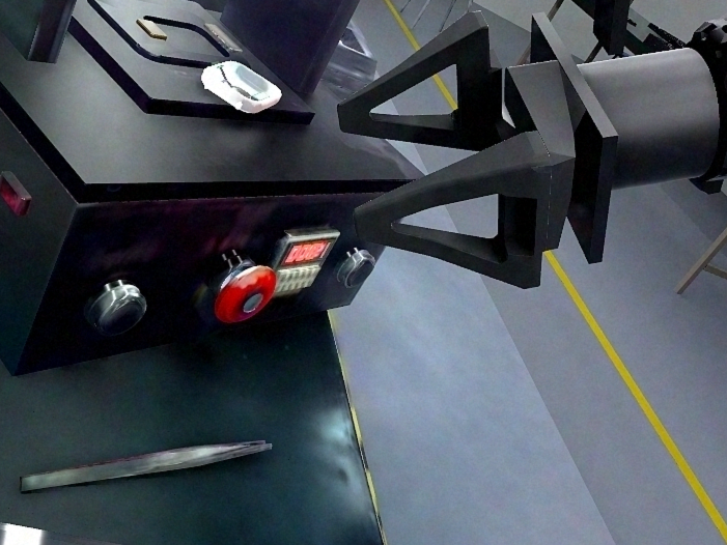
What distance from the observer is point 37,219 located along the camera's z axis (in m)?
0.38

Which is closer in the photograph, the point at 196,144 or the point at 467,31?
the point at 467,31

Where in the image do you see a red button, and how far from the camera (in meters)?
(246, 297), 0.446 meters

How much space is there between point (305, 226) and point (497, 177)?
21.5 centimetres

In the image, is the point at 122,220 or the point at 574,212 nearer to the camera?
the point at 574,212

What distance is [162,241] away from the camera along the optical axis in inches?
16.21

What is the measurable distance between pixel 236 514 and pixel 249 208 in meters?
0.16

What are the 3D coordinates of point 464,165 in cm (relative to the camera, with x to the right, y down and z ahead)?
(3.9, -4.1, 30.7)

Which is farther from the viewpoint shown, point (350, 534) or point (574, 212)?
point (350, 534)

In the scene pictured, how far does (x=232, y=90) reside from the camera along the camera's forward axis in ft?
1.50

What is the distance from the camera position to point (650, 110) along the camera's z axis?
0.33 meters

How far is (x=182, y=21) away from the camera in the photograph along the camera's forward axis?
526 mm

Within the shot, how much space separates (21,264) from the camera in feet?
1.27

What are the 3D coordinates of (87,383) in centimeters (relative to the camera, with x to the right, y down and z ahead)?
(-14.6, 5.9, 42.6)

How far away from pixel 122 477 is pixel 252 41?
33.7cm

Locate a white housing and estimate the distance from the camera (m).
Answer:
(222, 77), 0.484 m

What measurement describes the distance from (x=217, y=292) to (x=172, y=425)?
0.08m

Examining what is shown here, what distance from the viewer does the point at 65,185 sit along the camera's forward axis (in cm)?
35.8

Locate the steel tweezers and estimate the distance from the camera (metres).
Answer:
[148,462], 0.394 metres

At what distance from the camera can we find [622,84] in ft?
1.08
